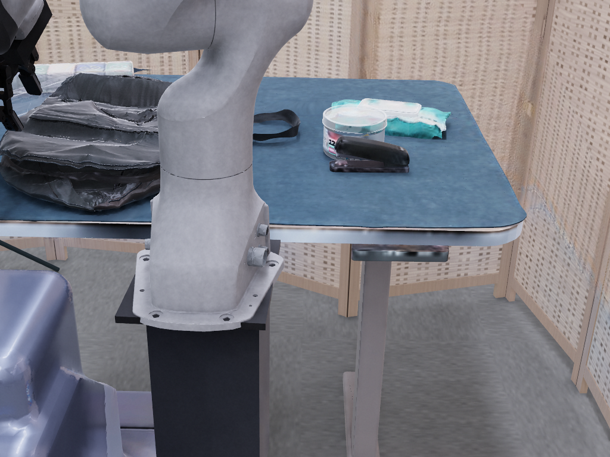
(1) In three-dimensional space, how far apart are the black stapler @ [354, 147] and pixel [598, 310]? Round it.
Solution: ~0.9 metres
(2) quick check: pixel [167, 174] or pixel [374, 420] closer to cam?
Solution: pixel [167, 174]
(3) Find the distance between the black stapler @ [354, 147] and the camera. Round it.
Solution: ~1.3 metres
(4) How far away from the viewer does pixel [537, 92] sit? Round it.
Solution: ~2.1 metres
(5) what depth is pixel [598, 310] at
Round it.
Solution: ~1.9 metres
